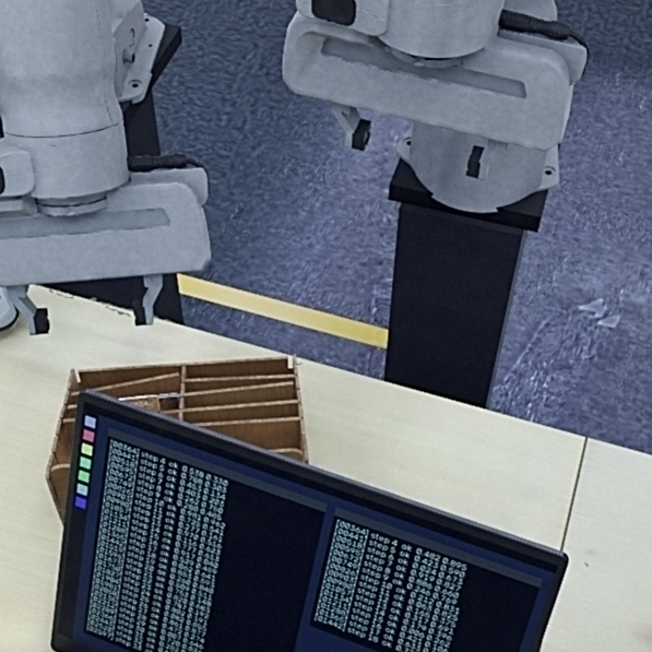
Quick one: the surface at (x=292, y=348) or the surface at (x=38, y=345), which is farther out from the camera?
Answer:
The surface at (x=292, y=348).
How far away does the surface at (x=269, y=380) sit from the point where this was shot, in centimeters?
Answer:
97 centimeters.
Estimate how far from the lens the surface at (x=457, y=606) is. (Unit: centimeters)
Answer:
74 centimeters.
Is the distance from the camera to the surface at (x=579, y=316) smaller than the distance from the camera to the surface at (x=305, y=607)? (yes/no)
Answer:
No.
